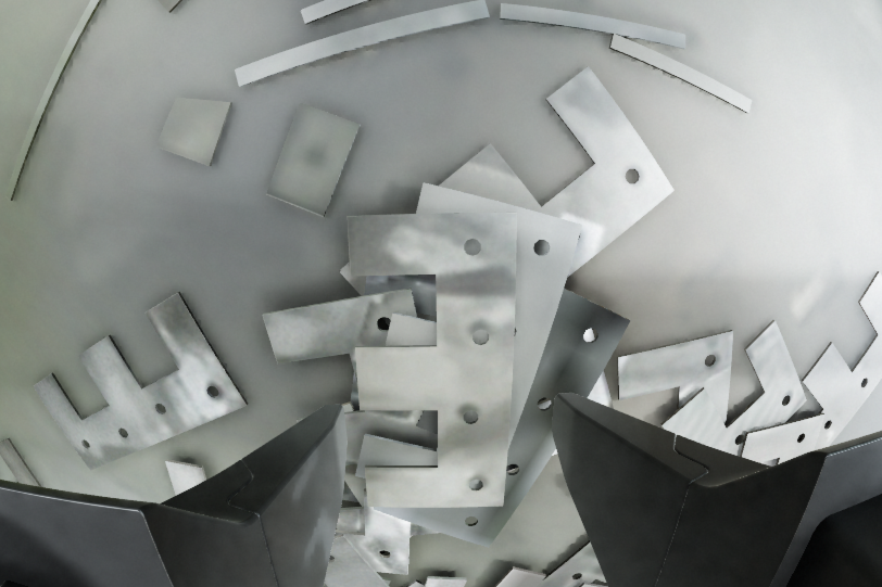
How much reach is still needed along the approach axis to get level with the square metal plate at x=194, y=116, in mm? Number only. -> 56
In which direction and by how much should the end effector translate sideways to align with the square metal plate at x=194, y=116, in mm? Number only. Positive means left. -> +78
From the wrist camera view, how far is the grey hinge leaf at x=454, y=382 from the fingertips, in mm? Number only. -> 43
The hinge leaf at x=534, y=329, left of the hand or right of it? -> right
